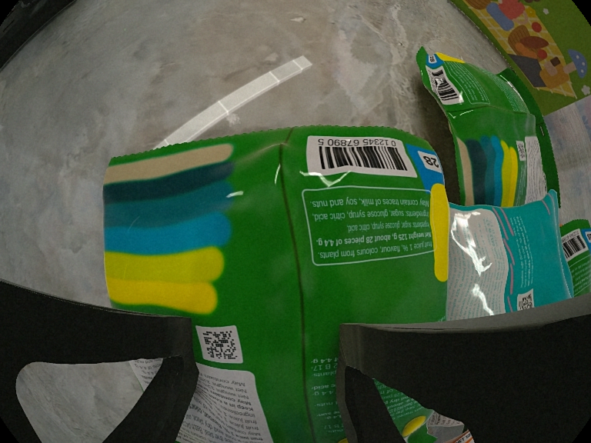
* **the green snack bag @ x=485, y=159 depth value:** 3.9 inches
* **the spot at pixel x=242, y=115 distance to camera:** 4.2 inches
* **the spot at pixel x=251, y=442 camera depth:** 2.4 inches
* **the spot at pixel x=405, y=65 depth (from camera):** 5.2 inches
